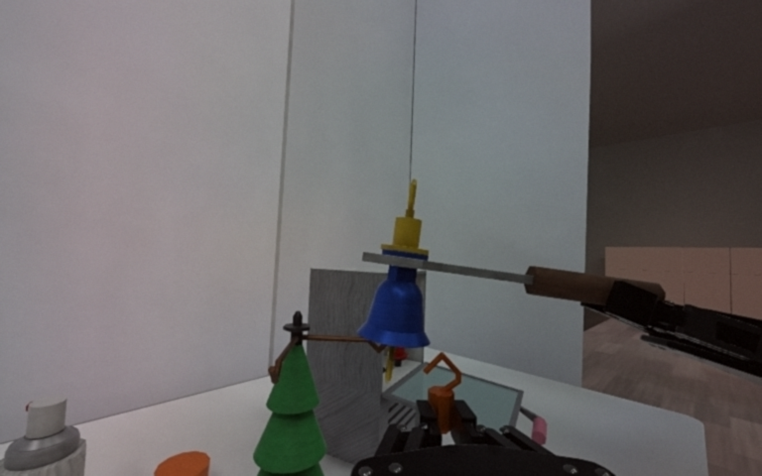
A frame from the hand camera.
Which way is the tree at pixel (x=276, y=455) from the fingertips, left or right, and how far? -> left: 0.100 m
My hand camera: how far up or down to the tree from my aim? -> down: 0.053 m
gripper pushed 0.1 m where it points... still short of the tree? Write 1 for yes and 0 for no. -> 0
